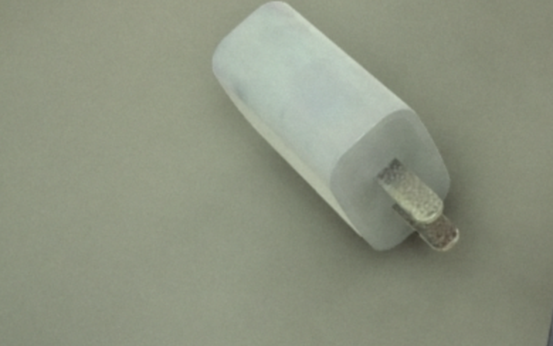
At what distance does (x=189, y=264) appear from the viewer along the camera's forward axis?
0.251 metres

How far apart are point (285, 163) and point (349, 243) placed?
2.9cm

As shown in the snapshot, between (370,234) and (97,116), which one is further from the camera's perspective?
(97,116)

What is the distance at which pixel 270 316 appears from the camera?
0.236 metres

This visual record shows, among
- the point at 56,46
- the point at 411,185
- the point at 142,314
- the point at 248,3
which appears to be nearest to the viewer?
the point at 411,185

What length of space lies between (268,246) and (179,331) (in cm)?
2.8

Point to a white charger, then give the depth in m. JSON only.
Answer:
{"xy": [275, 63], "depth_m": 0.217}

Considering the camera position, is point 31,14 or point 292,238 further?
point 31,14

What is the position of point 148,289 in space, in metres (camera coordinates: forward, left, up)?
(0.252, 0.030, -0.028)

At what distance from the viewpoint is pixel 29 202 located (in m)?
0.281

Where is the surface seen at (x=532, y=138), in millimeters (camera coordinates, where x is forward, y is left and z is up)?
(231, -57, 8)

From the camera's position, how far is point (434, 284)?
224 mm

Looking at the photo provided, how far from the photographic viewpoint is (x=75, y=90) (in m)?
0.294

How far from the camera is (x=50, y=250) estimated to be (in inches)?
10.62

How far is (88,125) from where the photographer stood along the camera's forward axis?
0.286m

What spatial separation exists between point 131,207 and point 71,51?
0.061m

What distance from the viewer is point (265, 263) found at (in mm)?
243
